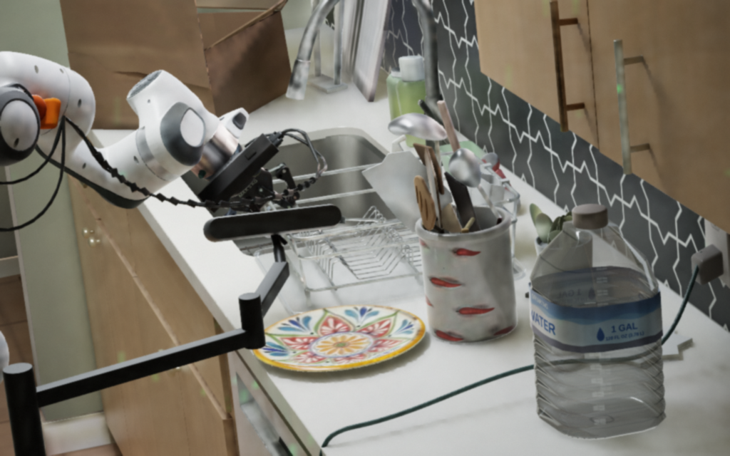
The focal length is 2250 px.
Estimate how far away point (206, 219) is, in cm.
409.0
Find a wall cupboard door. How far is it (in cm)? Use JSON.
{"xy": [552, 75], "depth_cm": 289.1}
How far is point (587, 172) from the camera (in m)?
3.756
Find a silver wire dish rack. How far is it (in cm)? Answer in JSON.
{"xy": [376, 225], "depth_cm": 354.4}
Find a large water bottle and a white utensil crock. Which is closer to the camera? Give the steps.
Large water bottle: pixel (596, 315), depth ~ 292.7 cm
White utensil crock: pixel (471, 281), depth ~ 333.5 cm
Depths: 292.7 < 333.5
Closer: large water bottle
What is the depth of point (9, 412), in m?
2.483
